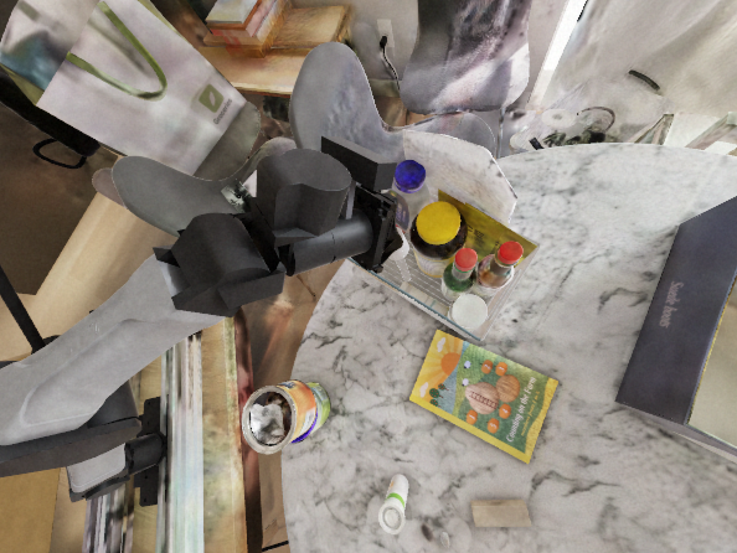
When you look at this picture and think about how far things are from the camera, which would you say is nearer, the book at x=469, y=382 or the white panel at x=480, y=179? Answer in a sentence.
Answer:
The white panel is closer.
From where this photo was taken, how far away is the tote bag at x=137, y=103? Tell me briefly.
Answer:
Close to 0.892m.
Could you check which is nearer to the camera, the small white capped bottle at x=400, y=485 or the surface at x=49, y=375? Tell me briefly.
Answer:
The surface at x=49, y=375, by the look of it.
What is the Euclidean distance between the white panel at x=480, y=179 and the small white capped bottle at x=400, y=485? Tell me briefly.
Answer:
Roughly 0.440m in a straight line.
